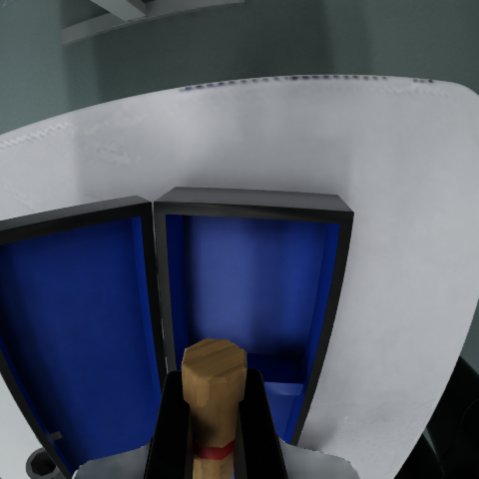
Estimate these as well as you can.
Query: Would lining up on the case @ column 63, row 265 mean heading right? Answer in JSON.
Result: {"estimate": false}
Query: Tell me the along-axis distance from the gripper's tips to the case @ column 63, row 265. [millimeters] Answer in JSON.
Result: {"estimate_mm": 29}
